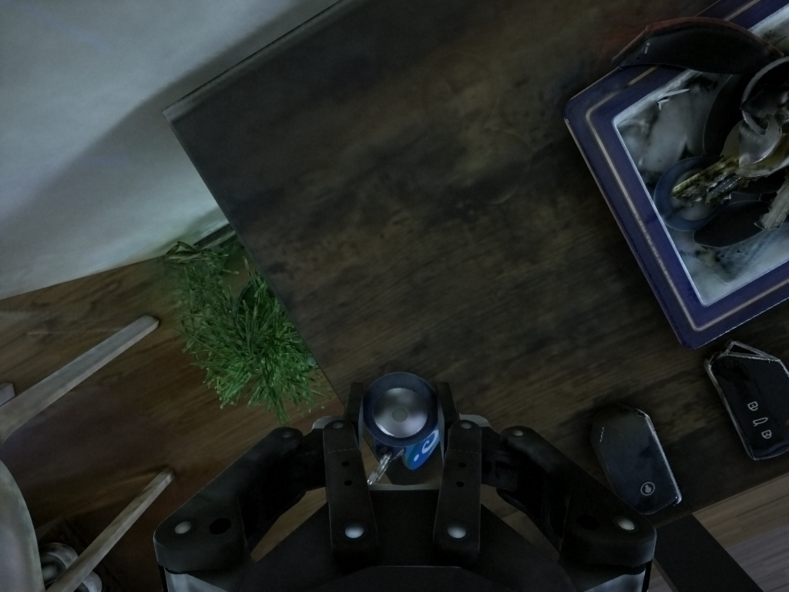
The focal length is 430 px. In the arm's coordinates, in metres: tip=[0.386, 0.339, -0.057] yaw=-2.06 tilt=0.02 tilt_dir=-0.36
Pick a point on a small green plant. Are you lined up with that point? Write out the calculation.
Small green plant: pixel (266, 324)
Going straight down, the gripper lands at: (399, 366)
Gap right in the image ~ -0.179 m
Gap up in the image ~ -0.078 m (measured in the arm's xy plane; from this camera angle, the point appears above the landing spot)
Image right, in the arm's axes = (cos(yaw), sin(yaw)) = (cos(-2.06), sin(-2.06)) = (-0.470, -0.883)
Image up, in the arm's axes = (-sin(yaw), cos(yaw)) = (0.883, -0.470)
Move = gap right * image right + gap up * image up = -0.179 * (-0.470, -0.883) + (-0.078) * (0.883, -0.470) = (0.015, 0.195) m
New position = tip + move = (0.386, 0.339) + (0.015, 0.195) = (0.401, 0.534) m
Length of the move = sqrt(0.015**2 + 0.195**2) = 0.196 m
Lined up (within 0.02 m)? 0.196 >= 0.02, so no
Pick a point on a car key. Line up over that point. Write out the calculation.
Car key: pixel (645, 472)
Going straight down, the gripper lands at: (399, 366)
Gap right in the image ~ 0.143 m
Gap up in the image ~ -0.060 m
Image right, in the arm's axes = (cos(yaw), sin(yaw)) = (cos(-2.06), sin(-2.06)) = (-0.470, -0.883)
Image up, in the arm's axes = (-sin(yaw), cos(yaw)) = (0.883, -0.470)
Move = gap right * image right + gap up * image up = 0.143 * (-0.470, -0.883) + (-0.060) * (0.883, -0.470) = (-0.120, -0.098) m
New position = tip + move = (0.386, 0.339) + (-0.120, -0.098) = (0.266, 0.241) m
Length of the move = sqrt((-0.120)**2 + (-0.098)**2) = 0.155 m
Already lined up (within 0.02 m)? 0.155 >= 0.02, so no
